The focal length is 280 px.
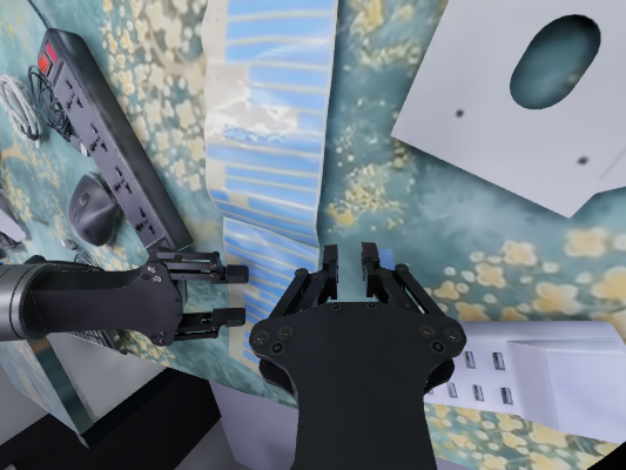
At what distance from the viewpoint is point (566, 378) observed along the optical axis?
137 mm

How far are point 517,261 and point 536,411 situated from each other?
0.295ft

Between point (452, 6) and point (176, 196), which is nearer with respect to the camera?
point (452, 6)

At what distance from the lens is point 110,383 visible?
1079 mm

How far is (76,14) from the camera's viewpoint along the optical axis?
0.284 meters

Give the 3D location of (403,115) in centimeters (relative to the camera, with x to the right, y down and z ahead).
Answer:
(5.1, -6.7, 15.1)

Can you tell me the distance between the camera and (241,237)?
0.264m

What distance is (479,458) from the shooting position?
21.5 centimetres

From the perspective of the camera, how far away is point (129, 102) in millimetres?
288

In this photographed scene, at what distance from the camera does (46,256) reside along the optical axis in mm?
559

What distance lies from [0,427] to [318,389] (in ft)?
6.519

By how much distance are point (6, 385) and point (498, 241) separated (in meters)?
1.991

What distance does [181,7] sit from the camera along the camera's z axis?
220 millimetres

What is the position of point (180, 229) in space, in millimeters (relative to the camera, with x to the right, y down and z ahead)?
(-136, -5, 297)

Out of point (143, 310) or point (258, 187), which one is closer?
point (258, 187)

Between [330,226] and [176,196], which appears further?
[176,196]

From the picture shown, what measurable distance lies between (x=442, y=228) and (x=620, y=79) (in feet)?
0.328
